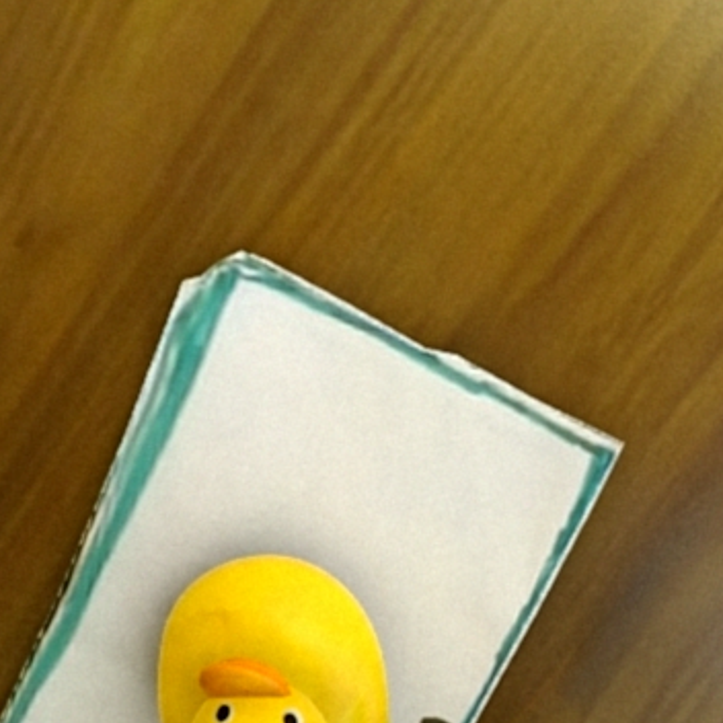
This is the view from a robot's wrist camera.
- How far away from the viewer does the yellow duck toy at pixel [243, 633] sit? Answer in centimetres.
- About 14 cm.
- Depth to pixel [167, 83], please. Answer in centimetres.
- 15 cm from the camera.
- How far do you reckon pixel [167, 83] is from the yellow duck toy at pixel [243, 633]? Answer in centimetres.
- The distance is about 12 cm.
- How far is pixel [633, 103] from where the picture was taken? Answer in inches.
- About 6 in.
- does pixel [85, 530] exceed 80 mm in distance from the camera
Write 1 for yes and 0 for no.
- 1
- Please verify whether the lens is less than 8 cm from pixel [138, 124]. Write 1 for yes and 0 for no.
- 0
